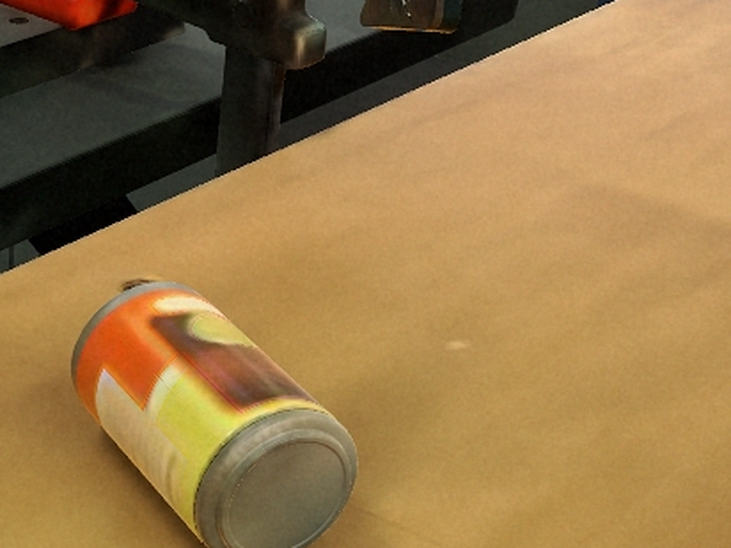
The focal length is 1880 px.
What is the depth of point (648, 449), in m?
0.347
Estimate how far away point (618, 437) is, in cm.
35.0
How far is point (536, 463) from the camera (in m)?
0.339
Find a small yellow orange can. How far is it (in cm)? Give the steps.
Location: (233, 431)
Edge pixels: (151, 482), (273, 360)
Span in the image = √((273 − 151)² + (482 − 360)²) = 173 px
Real span ≈ 2.8 cm
Distance = focal length × real span ÷ span in the image = 1880 × 2.8 ÷ 173 = 30.4 cm
